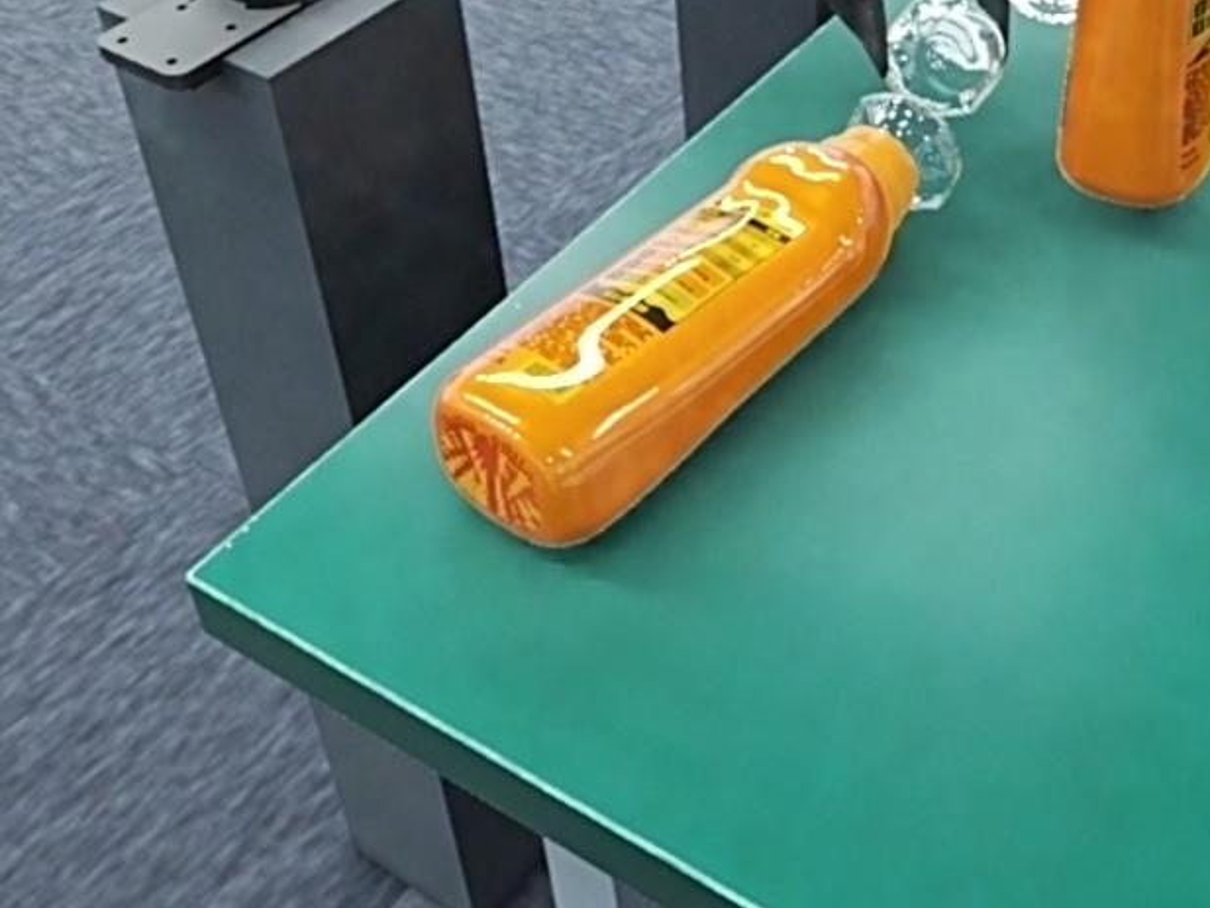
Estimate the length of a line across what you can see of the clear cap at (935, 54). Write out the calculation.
Real size ≈ 5.8 cm
Endpoints: (890, 54), (1003, 54)
Apparent size = 1003 − 890 = 113 px
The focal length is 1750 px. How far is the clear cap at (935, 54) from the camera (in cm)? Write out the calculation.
Distance from the camera = focal length × real size / apparent size = 1750 × 5.8 / 113 = 89.8 cm
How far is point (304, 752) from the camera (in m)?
1.534
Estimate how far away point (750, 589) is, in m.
0.705
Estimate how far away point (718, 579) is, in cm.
71.0
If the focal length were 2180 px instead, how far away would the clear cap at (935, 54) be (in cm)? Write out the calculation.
Distance from the camera = focal length × real size / apparent size = 2180 × 5.8 / 113 = 111.9 cm
